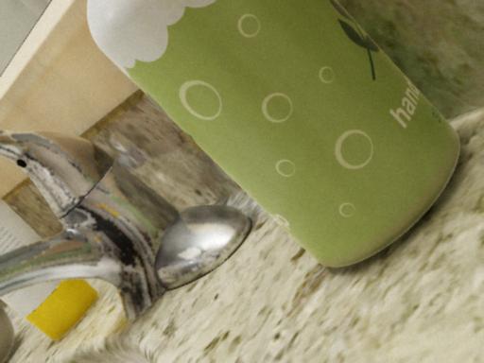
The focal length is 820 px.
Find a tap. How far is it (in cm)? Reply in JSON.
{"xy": [121, 212], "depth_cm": 42.4}
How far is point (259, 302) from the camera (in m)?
0.319
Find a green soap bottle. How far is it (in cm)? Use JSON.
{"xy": [243, 68], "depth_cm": 24.4}
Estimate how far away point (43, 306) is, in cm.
52.8
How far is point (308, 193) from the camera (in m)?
0.259
